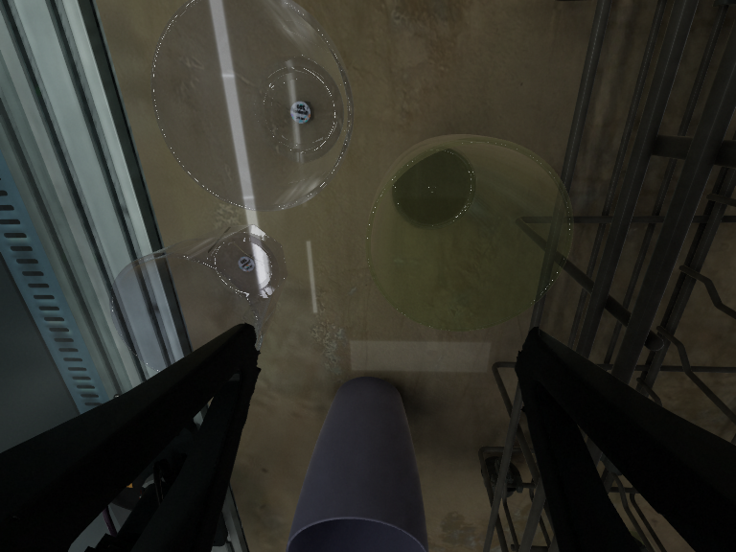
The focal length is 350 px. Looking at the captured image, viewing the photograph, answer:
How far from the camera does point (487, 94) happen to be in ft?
0.700

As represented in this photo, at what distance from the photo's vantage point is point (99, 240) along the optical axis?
0.277 metres

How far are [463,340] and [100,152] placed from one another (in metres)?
0.306

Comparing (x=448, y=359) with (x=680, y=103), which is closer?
(x=680, y=103)

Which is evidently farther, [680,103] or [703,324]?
[703,324]

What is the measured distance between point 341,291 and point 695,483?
0.242 m

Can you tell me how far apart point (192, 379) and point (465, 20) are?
0.229 meters

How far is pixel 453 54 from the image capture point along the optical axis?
0.675 feet

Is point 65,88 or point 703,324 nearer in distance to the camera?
point 65,88

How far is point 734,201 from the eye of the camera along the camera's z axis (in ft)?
0.582

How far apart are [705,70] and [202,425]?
26.6 cm

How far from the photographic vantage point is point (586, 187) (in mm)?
233

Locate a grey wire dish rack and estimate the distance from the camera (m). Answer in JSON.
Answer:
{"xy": [710, 148], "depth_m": 0.076}

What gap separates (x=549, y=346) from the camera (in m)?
0.079

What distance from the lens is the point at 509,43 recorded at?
20.2cm

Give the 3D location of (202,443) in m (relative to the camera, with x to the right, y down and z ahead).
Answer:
(-0.038, 0.038, 0.080)

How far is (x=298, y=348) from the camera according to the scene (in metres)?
0.301

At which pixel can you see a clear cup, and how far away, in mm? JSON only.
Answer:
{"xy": [284, 95], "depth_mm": 212}

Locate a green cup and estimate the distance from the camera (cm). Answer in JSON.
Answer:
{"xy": [488, 198], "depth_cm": 21.2}

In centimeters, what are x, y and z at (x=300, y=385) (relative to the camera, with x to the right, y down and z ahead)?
(-6.2, 10.0, 31.9)
